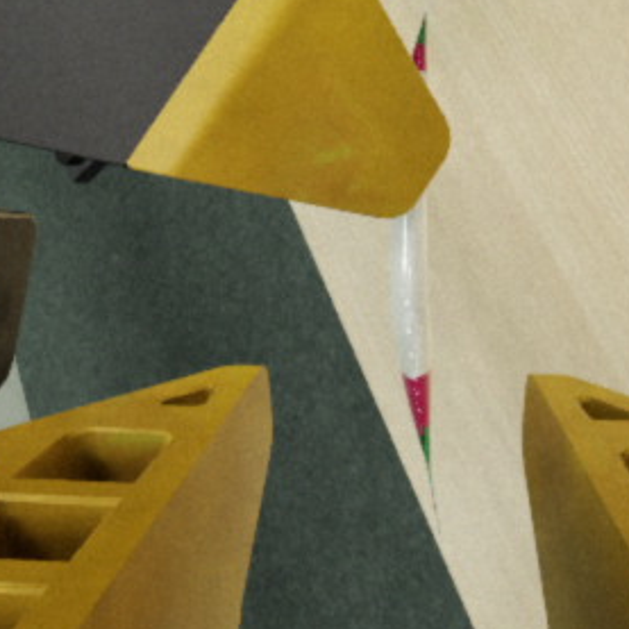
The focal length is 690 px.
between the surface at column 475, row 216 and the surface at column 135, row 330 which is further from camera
the surface at column 135, row 330

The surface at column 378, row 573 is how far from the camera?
roughly 1177 mm

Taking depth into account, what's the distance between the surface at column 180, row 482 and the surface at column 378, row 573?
roughly 1174 mm

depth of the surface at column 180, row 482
roughly 68 mm

